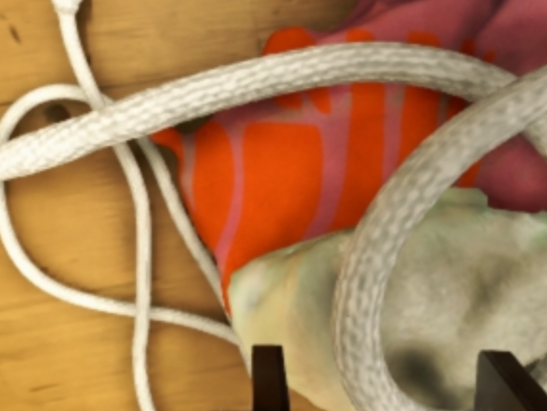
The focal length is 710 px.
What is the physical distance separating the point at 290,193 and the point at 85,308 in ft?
0.33

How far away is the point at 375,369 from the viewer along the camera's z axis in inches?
7.63

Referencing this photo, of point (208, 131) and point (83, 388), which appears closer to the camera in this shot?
point (208, 131)

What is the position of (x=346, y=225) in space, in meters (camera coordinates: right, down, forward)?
(0.026, 0.007, 0.252)

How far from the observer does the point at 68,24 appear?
0.812 ft

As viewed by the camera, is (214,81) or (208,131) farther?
(208,131)

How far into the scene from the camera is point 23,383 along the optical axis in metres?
0.29

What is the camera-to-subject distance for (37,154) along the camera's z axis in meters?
0.24

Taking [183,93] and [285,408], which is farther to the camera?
[183,93]

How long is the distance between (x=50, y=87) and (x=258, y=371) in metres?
0.16

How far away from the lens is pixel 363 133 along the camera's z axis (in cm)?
24.0

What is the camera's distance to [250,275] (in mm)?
250

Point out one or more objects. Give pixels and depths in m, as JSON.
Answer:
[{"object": "thin white rope", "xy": [141, 314], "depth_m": 0.274}, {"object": "thick white rope", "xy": [273, 73], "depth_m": 0.219}]

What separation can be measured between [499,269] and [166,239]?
0.13m

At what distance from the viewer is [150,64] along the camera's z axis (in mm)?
267

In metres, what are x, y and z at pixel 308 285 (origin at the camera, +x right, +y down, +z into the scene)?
(0.010, 0.024, 0.215)

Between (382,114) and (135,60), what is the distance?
0.10 meters

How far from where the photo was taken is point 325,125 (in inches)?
9.44
